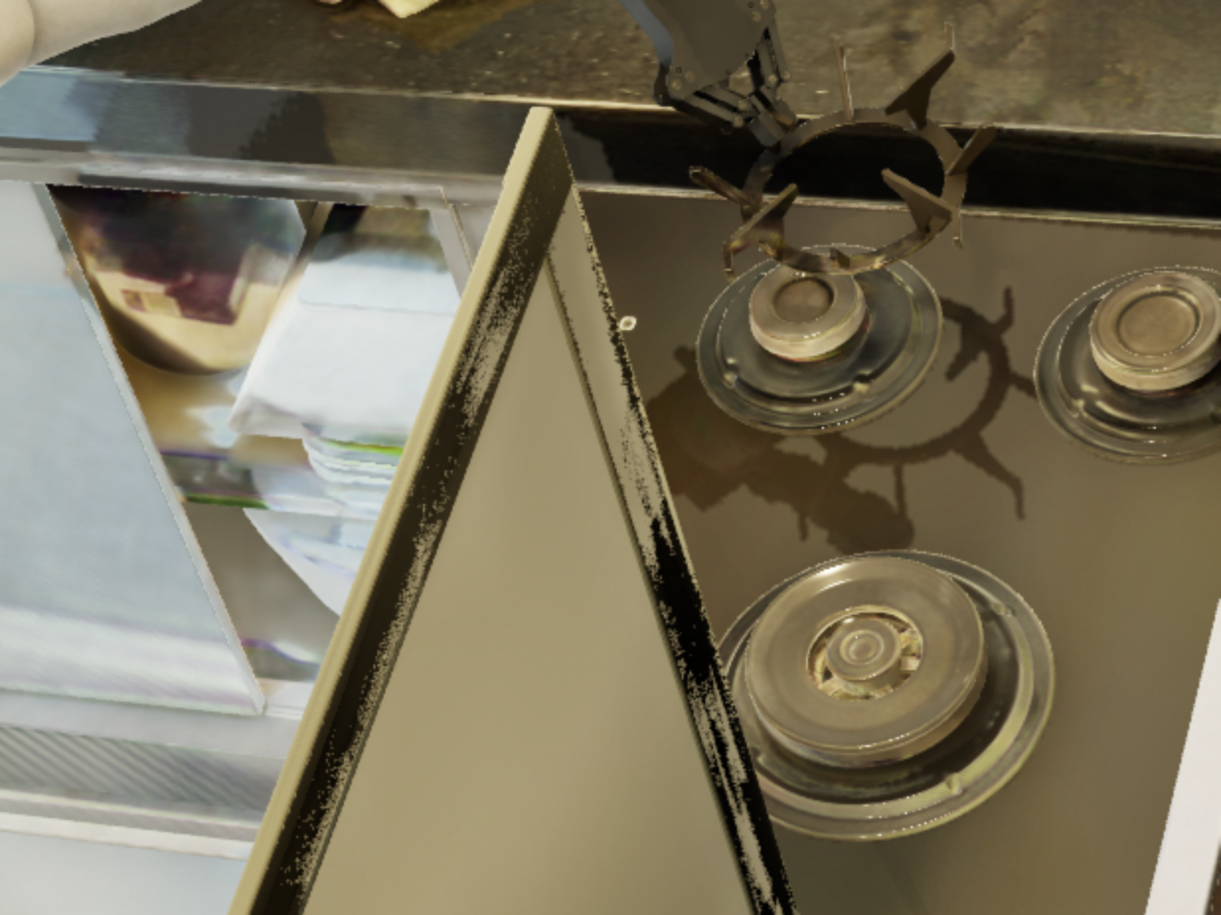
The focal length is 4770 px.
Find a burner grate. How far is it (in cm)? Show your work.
Location: (901, 109)
Edges: (707, 189), (993, 122)
Span in the image = √((993 − 707)² + (189 − 122)²) = 294 px
True span ≈ 17.5 cm
Depth = focal length × true span ÷ span in the image = 4770 × 17.5 ÷ 294 = 283.9 cm
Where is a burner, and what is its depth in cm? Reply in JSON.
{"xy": [1146, 386], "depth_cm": 274.9}
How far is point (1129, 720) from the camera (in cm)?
262.8
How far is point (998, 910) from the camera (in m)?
2.565
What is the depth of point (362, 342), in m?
3.400
